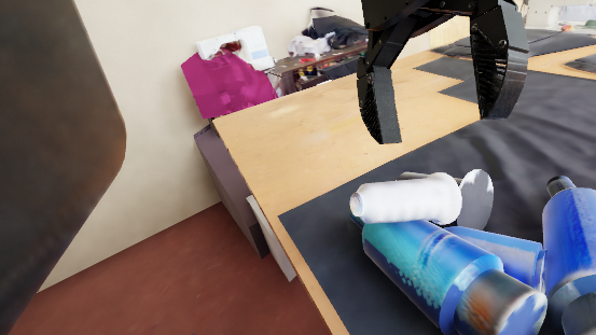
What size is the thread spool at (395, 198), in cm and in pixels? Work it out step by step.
Actual span ≈ 12.3 cm
Opposite edges: (350, 198), (462, 198)
Span in pixels = 462 − 350 = 112 px
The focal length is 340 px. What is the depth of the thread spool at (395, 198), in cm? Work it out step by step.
Depth = focal length × actual span ÷ span in pixels = 340 × 12.3 ÷ 112 = 37.3 cm
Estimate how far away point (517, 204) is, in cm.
44.3
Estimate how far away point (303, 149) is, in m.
0.694
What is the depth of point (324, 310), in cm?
35.5
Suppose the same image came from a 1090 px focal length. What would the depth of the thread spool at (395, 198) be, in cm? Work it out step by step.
Depth = focal length × actual span ÷ span in pixels = 1090 × 12.3 ÷ 112 = 119.7 cm
